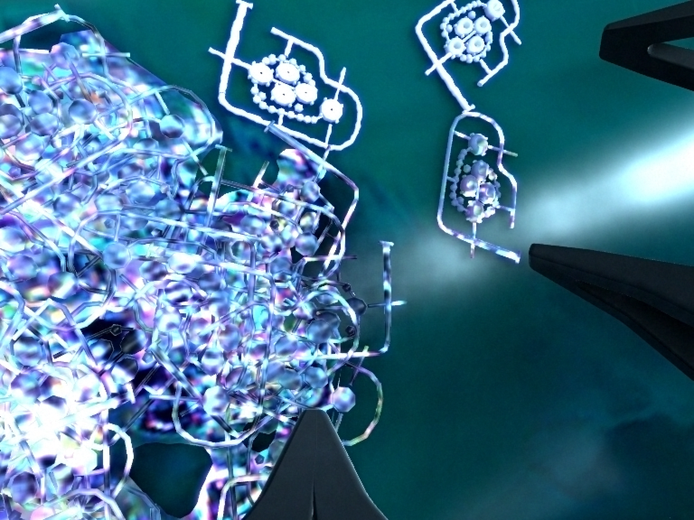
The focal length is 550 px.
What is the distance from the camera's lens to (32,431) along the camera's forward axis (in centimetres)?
13.7

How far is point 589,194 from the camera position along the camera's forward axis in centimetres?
23.0

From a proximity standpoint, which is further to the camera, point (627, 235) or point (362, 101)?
point (627, 235)

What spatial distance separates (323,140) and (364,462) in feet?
0.369

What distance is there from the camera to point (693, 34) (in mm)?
169

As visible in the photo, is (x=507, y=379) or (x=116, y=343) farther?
(x=507, y=379)

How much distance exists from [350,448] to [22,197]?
12.5 cm

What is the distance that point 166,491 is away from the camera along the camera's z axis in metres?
0.164

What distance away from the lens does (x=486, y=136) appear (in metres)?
0.216

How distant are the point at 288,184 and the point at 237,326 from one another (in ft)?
0.158

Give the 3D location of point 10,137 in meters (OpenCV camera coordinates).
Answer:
(-0.091, -0.033, 0.148)

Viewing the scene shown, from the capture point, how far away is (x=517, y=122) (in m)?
0.222

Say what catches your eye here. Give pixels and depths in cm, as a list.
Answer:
- tangled beaded ornaments (320, 327): 16.2 cm
- beaded ornament (478, 172): 20.9 cm

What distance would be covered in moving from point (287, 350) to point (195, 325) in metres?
0.027

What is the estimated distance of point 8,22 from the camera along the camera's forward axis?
164 mm

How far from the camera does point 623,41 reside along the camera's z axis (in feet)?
0.596

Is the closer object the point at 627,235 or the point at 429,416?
the point at 429,416

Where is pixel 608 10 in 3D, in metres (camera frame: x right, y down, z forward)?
(0.117, -0.112, 0.245)
